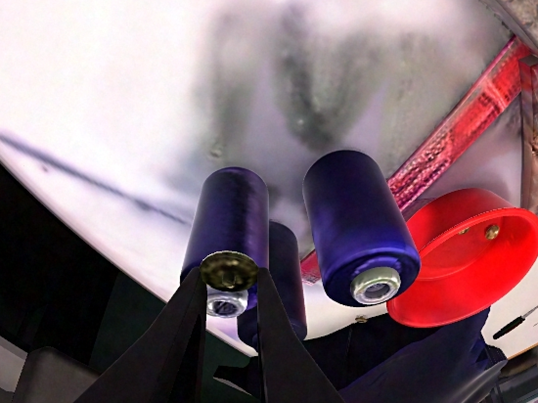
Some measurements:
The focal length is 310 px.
the depth at the dark purple thread spool at <345, 232>? Say it as you would aloud.
six inches
how far ahead of the gripper tips is the red strip at <482, 95> along its axis
Say it as you would aloud.
four inches
Say whether the arm needs to shift left or right to align with the dark purple thread spool at <345, 232>.
right
What left-right shift would put the TCP in line with the red strip at <482, 95>? Say it as you would aloud.
six inches to the right
